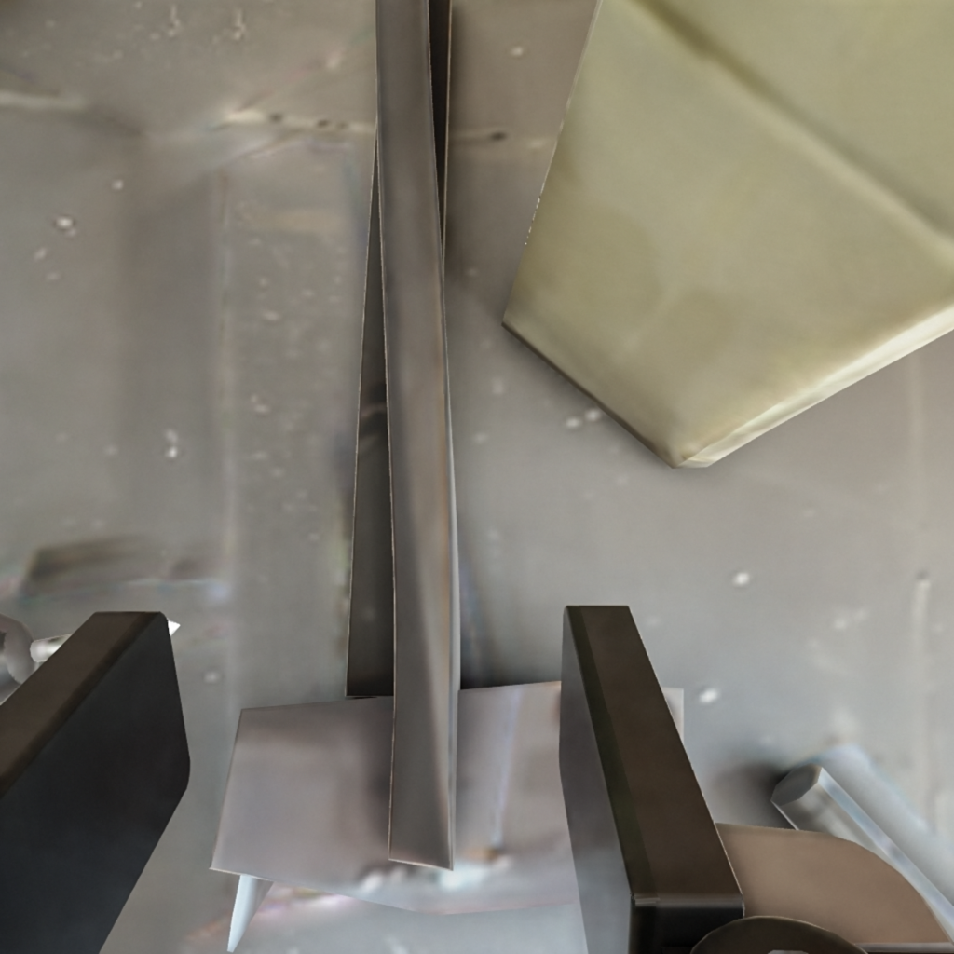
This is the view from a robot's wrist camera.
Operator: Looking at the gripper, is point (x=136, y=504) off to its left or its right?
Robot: left
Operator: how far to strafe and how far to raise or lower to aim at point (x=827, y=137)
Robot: 2.0 inches to the right, 2.3 inches up
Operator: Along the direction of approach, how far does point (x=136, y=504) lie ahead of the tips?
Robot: 4.9 inches
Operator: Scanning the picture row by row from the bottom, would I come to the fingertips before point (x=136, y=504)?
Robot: yes
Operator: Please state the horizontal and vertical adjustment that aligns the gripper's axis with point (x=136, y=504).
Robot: 3.2 inches to the left, 0.9 inches down
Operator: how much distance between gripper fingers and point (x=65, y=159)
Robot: 8.3 inches
